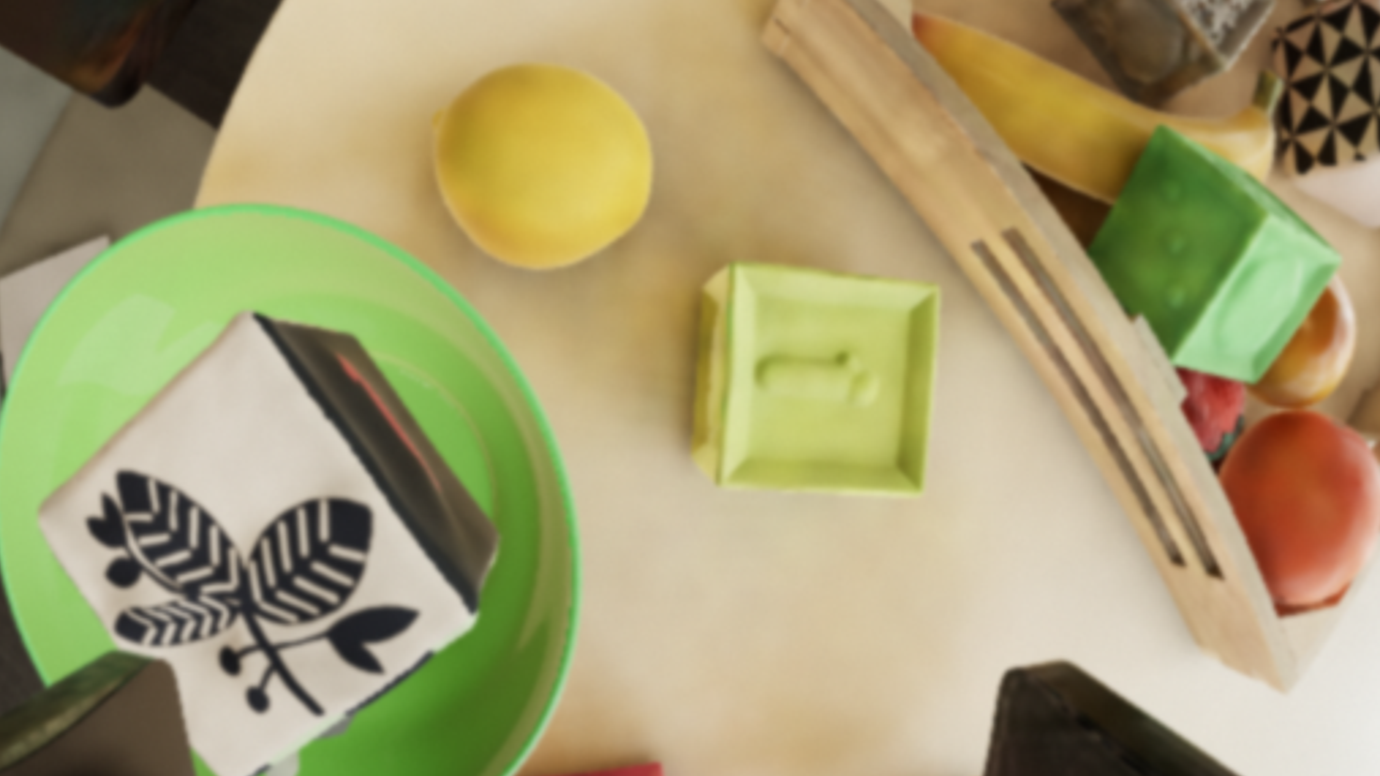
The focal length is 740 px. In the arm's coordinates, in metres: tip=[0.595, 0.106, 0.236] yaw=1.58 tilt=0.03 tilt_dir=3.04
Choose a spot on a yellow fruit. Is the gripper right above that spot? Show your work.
Yellow fruit: at (513, 126)
Spot straight below the gripper: (603, 501)
Gap right in the image ≈ -0.021 m
Gap up in the image ≈ 0.099 m
Image right, in the arm's axes = (cos(yaw), sin(yaw)) = (cos(1.58), sin(1.58)) = (-0.009, 1.000)
Image up, in the arm's axes = (-sin(yaw), cos(yaw)) = (-1.000, -0.009)
Move = gap right * image right + gap up * image up = -0.021 * (-0.009, 1.000) + 0.099 * (-1.000, -0.009) = (-0.099, -0.022) m
Goal = tip + move = (0.595, 0.106) + (-0.099, -0.022) = (0.496, 0.084) m
Length of the move = sqrt((-0.099)^2 + (-0.022)^2) = 0.101 m
Lined up (within 0.02 m)? 0.101 >= 0.02, so no
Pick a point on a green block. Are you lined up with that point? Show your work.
Green block: at (1171, 232)
Spot straight below the gripper: (603, 501)
Gap right in the image ≈ 0.168 m
Gap up in the image ≈ 0.080 m
Image right, in the arm's axes = (cos(yaw), sin(yaw)) = (cos(1.58), sin(1.58)) = (-0.009, 1.000)
Image up, in the arm's axes = (-sin(yaw), cos(yaw)) = (-1.000, -0.009)
Move = gap right * image right + gap up * image up = 0.168 * (-0.009, 1.000) + 0.080 * (-1.000, -0.009) = (-0.082, 0.167) m
Goal = tip + move = (0.595, 0.106) + (-0.082, 0.167) = (0.513, 0.273) m
Length of the move = sqrt((-0.082)^2 + 0.167^2) = 0.186 m
Lined up (within 0.02 m)? 0.186 >= 0.02, so no
